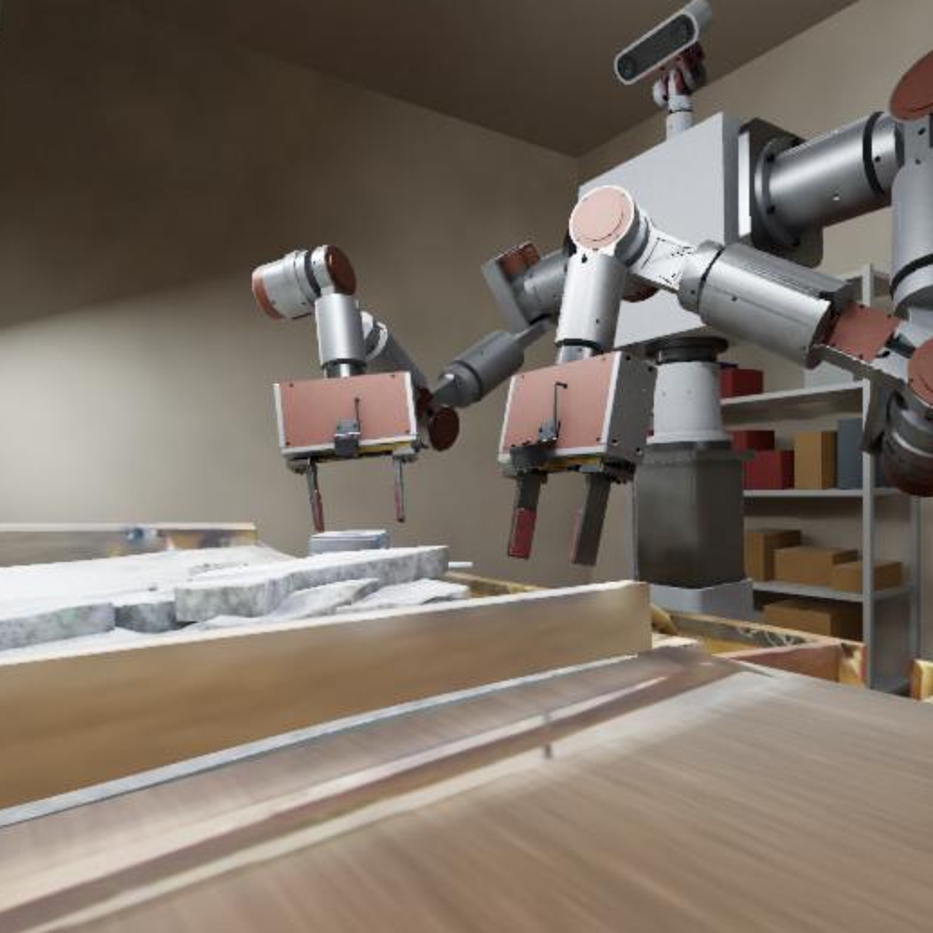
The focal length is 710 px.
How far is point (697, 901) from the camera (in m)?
0.157
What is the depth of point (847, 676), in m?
0.636
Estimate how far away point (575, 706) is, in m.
0.290
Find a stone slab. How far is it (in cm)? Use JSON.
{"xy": [227, 589], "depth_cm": 46.6}
